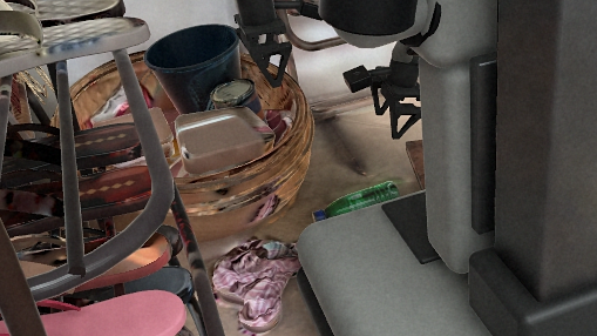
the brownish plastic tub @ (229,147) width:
175 millimeters.
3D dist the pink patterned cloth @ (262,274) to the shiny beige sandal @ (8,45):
630 millimeters.
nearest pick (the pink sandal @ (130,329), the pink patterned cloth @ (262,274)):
The pink sandal.
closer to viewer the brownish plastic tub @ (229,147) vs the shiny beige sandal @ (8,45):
The shiny beige sandal.
